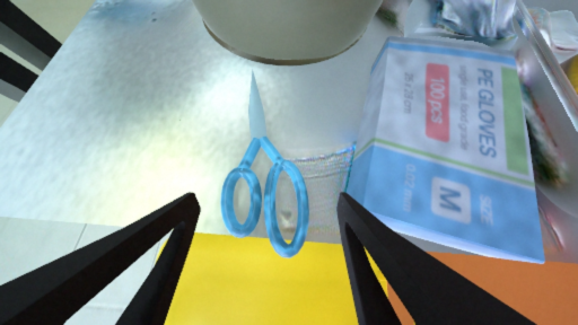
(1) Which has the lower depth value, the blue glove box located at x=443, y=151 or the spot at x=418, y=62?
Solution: The blue glove box located at x=443, y=151.
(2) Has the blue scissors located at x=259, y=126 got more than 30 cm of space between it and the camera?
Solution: No.
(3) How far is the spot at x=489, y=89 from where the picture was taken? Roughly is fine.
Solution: About 14 cm.
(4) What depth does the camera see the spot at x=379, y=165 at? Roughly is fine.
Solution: About 12 cm.
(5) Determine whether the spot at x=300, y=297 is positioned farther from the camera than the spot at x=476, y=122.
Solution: Yes.
